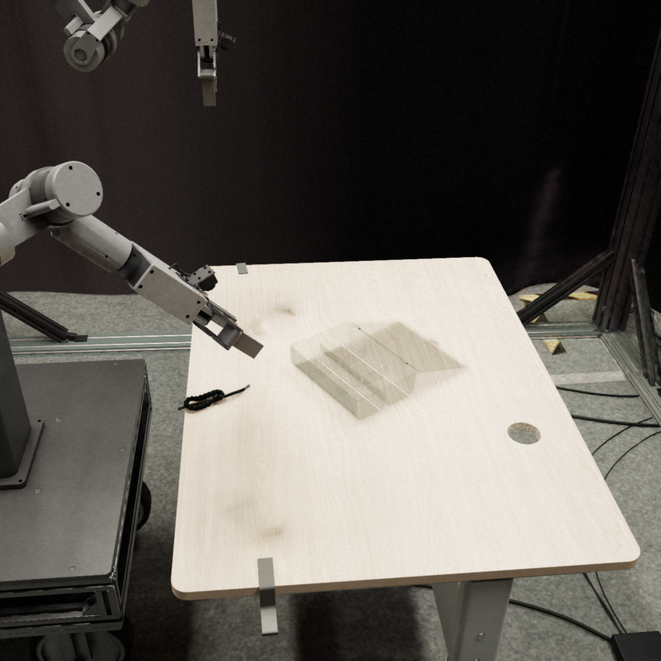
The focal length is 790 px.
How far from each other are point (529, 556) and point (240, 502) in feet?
1.264

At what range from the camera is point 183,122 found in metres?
2.473

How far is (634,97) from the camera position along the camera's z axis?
2408 millimetres

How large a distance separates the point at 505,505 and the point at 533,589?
74.9 cm

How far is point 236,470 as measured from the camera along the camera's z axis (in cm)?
112.9

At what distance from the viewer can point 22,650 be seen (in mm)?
1587

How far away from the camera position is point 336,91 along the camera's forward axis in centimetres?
249.1

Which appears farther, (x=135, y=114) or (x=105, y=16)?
(x=135, y=114)

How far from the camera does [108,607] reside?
1284mm

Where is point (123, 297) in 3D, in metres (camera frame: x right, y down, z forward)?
(-0.701, -0.111, 2.691)

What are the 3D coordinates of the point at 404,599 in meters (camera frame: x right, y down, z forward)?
(0.158, 0.576, 1.697)

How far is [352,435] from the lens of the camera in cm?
119.3

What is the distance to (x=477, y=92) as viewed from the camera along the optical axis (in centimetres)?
245.9

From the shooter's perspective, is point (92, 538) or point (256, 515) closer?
point (256, 515)

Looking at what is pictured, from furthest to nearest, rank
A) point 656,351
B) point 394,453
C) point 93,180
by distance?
point 656,351 → point 394,453 → point 93,180

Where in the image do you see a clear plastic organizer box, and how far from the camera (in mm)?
[357, 378], 1280 mm

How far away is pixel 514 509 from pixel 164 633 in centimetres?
88.9

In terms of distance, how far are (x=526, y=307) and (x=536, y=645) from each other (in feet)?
3.808
